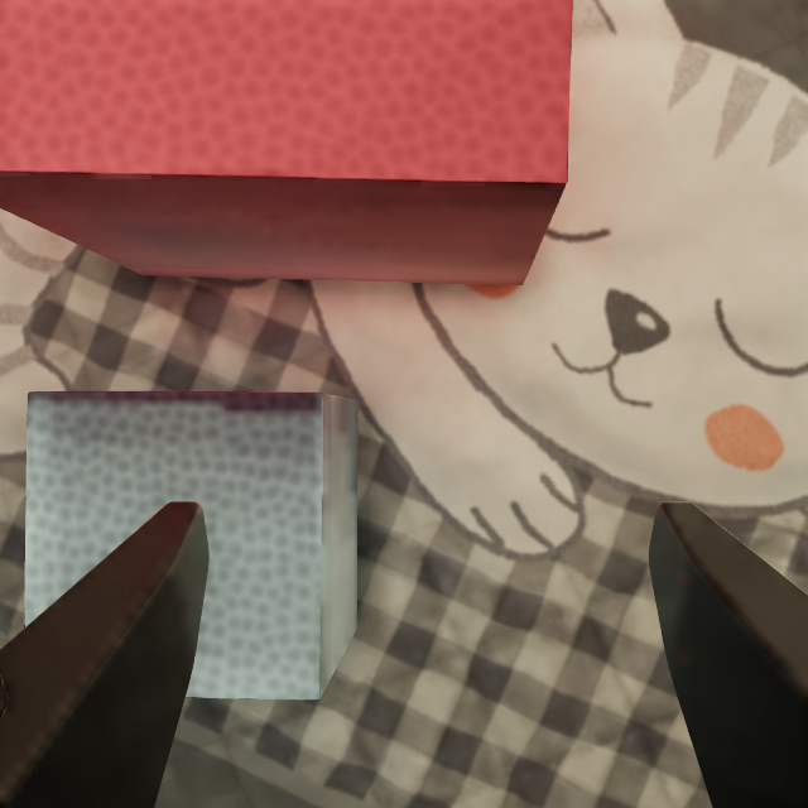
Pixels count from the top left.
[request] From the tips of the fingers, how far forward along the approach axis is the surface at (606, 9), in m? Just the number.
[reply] 0.159
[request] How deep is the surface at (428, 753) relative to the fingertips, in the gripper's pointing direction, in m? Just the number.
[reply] 0.056
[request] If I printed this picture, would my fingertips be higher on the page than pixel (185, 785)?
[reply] yes
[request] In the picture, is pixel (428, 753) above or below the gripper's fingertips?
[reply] below
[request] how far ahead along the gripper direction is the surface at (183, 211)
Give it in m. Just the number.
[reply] 0.062
